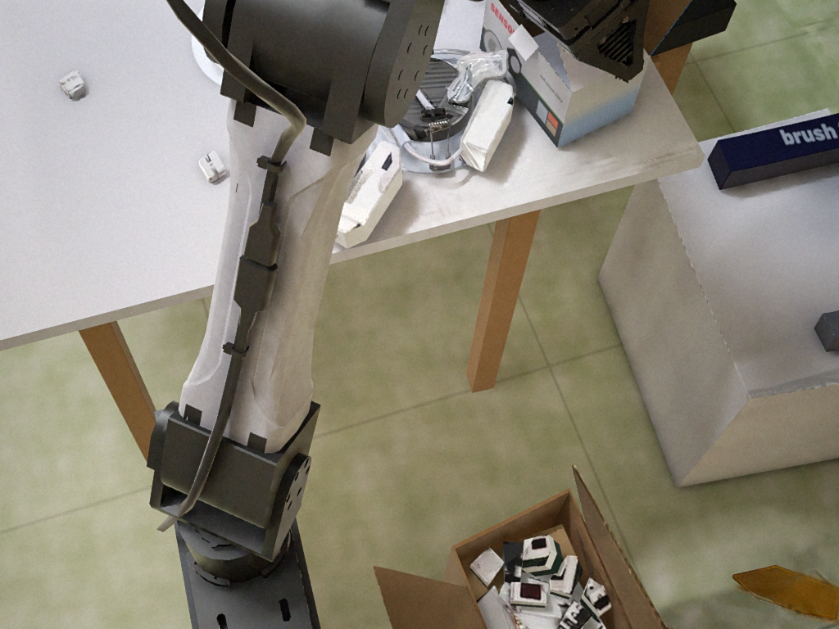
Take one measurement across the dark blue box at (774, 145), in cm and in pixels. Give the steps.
Actual size ≈ 5.6 cm
Endpoints: (771, 128), (781, 175)
Size in the image = sqrt((781 - 771)^2 + (175 - 128)^2) = 48 px
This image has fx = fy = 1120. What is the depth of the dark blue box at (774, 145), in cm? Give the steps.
Distance = focal length * actual size / size in the image = 1120 * 5.6 / 48 = 130.7 cm
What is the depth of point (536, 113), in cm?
91.8
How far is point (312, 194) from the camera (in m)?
0.526
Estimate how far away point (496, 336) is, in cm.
128.5
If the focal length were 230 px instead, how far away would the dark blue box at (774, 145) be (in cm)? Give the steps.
Distance = focal length * actual size / size in the image = 230 * 5.6 / 48 = 26.8 cm
